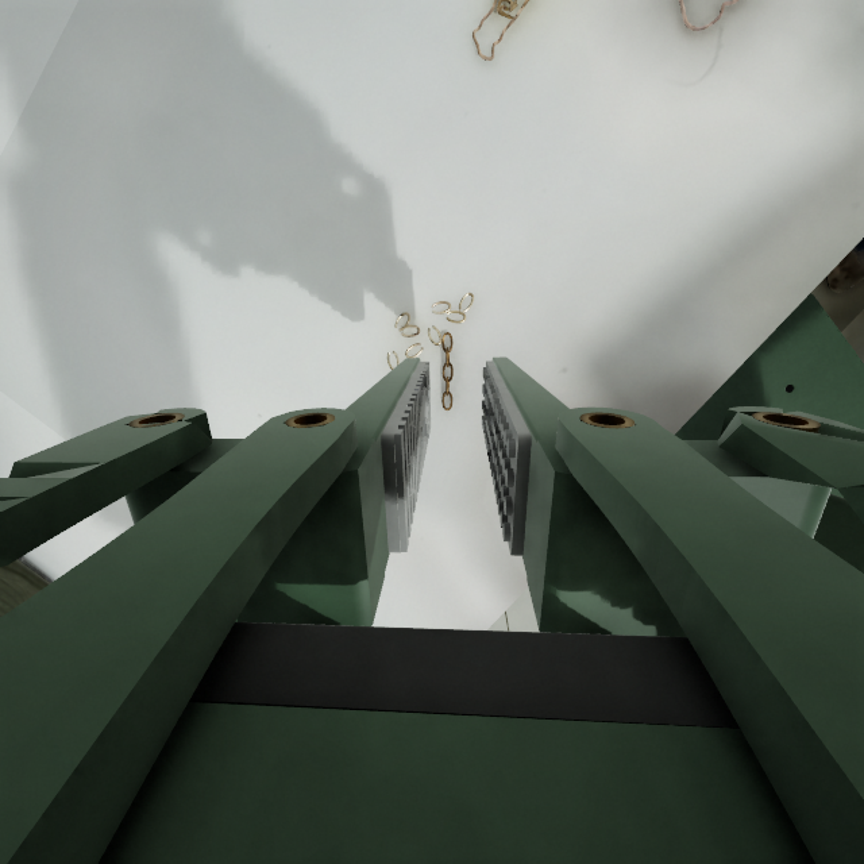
| the spot at pixel (7, 103) from gripper fingertips | 28 cm. |
| the spot at pixel (41, 12) from gripper fingertips | 28 cm. |
| the spot at pixel (15, 61) from gripper fingertips | 28 cm. |
